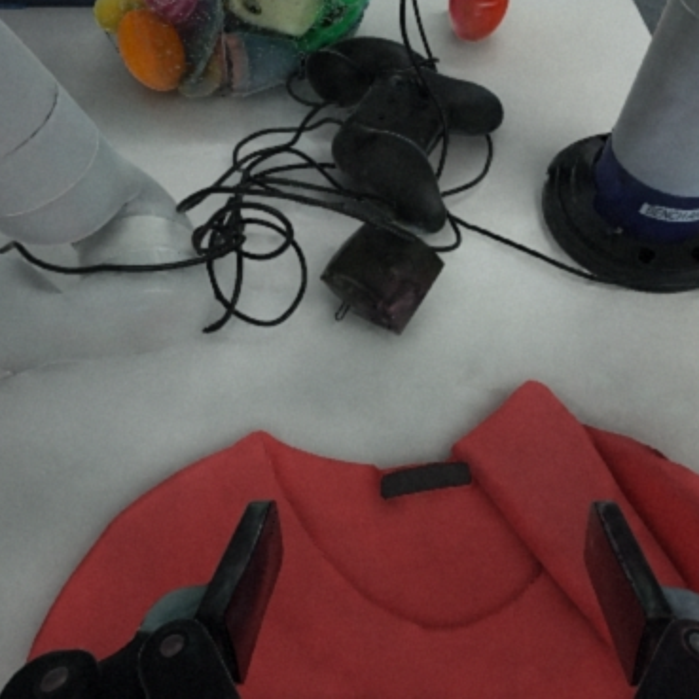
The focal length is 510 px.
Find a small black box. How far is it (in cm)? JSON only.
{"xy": [400, 279], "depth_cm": 31.5}
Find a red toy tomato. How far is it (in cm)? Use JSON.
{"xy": [478, 17], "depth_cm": 49.3}
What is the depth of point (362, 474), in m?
0.30
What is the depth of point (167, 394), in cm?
32.5
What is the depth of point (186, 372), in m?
0.33
